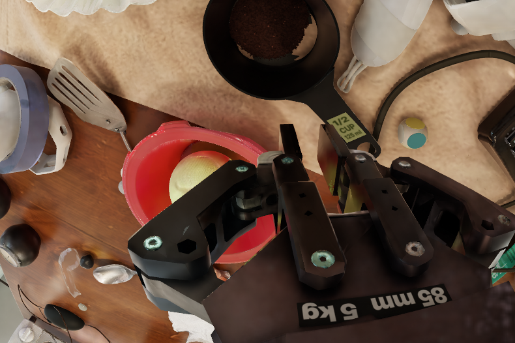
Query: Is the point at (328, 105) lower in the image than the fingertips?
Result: no
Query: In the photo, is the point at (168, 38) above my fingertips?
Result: yes
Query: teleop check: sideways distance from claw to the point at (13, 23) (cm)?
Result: 26 to the left
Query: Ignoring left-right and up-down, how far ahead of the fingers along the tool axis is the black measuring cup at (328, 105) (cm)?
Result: 5
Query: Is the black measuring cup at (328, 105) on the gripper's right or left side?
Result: right
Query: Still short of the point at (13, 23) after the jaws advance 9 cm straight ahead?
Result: yes
